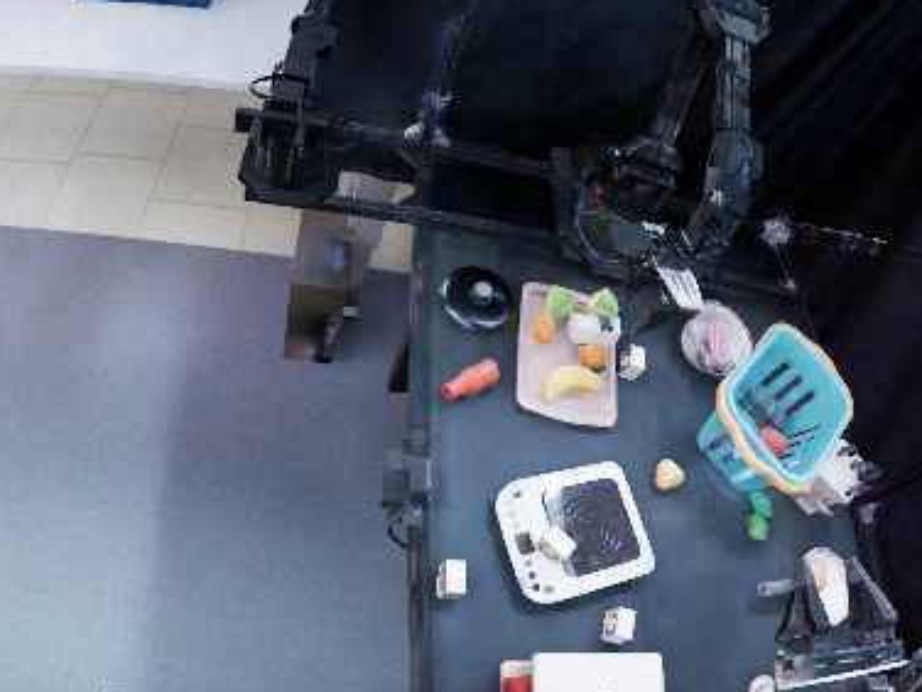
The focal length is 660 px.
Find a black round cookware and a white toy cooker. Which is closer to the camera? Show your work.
Black round cookware: at (476, 305), depth ≈ 92.6 cm
White toy cooker: at (530, 511), depth ≈ 78.4 cm
Compare the depths: 78.4 < 92.6
Answer: white toy cooker
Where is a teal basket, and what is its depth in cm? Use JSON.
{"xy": [837, 411], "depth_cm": 94.3}
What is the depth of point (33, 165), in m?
1.628
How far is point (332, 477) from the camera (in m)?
1.529
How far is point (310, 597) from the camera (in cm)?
137.7
